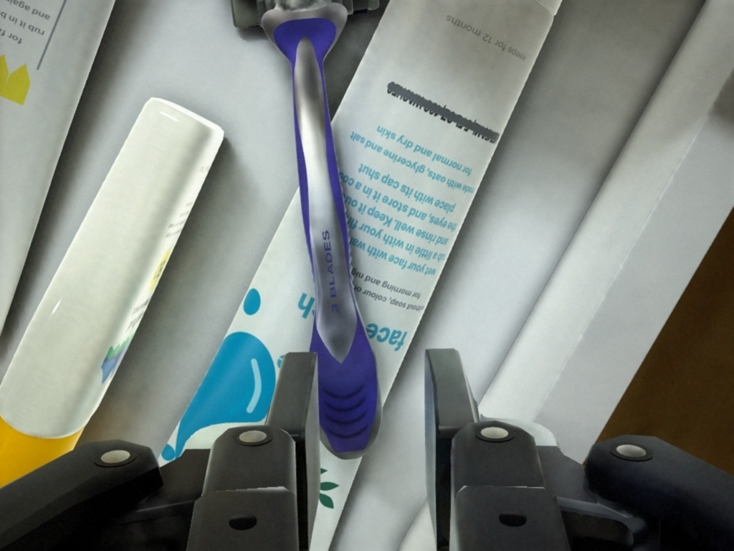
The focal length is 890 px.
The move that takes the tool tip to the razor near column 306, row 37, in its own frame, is 1.6cm to the left, 7.0cm up and 6.3cm forward.
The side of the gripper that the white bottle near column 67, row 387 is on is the left.
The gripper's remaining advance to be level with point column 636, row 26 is 8.8cm.
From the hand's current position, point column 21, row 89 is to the left.
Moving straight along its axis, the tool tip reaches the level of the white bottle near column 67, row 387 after 3.8cm.
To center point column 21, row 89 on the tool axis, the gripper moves 8.8cm to the left and 5.8cm up.
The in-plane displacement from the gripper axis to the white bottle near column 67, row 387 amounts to 7.3cm to the left and 1.2cm down.
